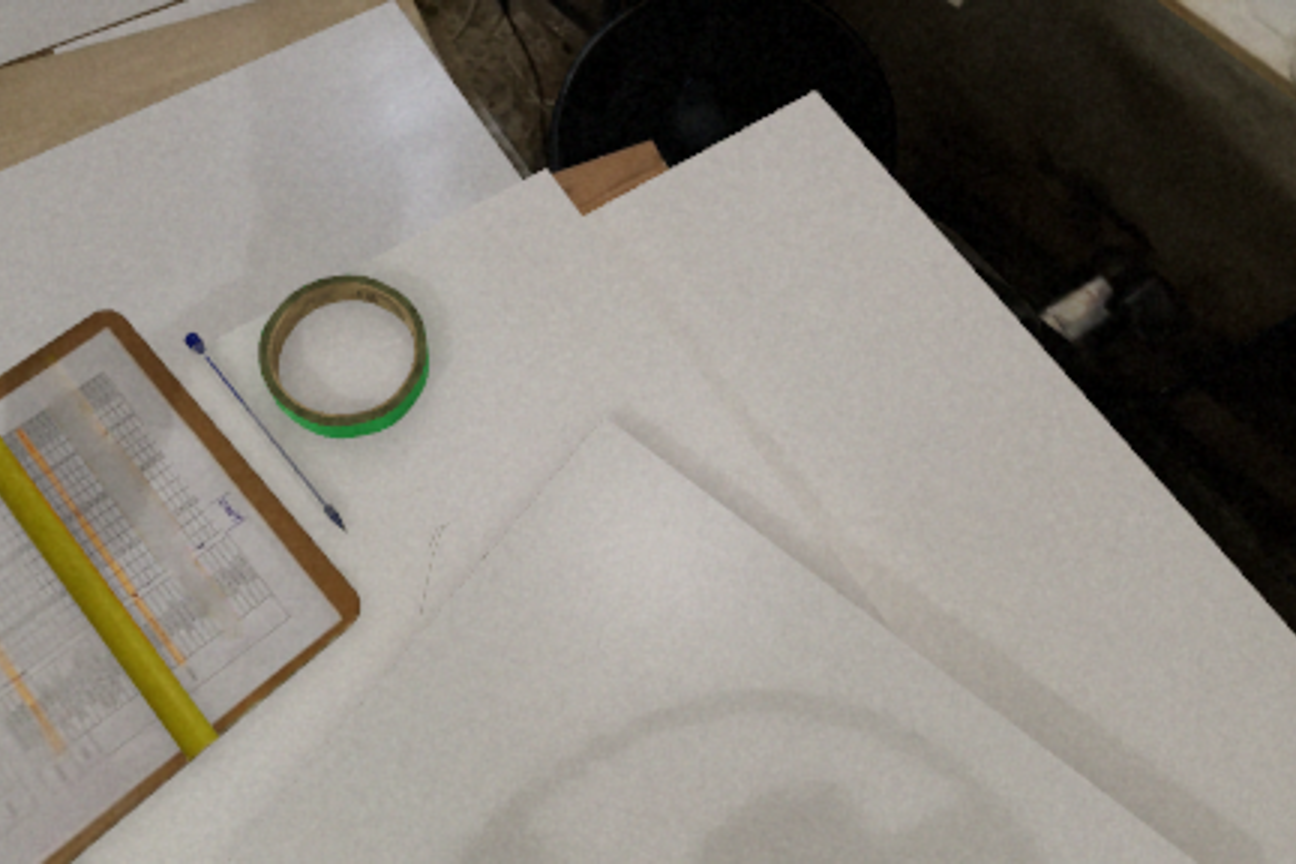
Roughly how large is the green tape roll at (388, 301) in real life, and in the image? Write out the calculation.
Real span ≈ 9.0 cm
Edges: (258, 357), (428, 357)
Span in the image = 428 - 258 = 170 px
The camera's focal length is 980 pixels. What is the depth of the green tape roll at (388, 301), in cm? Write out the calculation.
Distance from the camera = focal length * real span / span in the image = 980 * 9.0 / 170 = 51.9 cm
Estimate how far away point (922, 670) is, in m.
0.484
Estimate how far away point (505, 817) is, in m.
0.449
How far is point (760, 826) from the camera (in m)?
0.454
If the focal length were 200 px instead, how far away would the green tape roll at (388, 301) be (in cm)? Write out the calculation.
Distance from the camera = focal length * real span / span in the image = 200 * 9.0 / 170 = 10.6 cm
